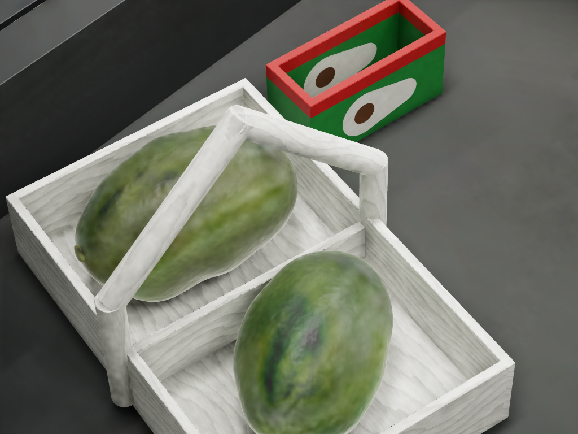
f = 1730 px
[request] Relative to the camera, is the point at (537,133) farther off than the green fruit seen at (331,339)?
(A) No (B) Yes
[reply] B
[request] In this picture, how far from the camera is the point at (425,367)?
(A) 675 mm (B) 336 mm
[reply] A
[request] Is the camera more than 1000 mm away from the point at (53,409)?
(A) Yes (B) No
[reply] B
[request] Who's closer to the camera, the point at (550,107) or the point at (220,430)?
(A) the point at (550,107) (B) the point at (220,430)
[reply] B
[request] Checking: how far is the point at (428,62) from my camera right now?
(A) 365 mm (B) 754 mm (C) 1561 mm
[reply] B
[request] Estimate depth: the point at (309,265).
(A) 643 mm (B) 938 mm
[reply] A
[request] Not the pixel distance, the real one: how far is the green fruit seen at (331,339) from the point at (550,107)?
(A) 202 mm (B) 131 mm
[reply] A
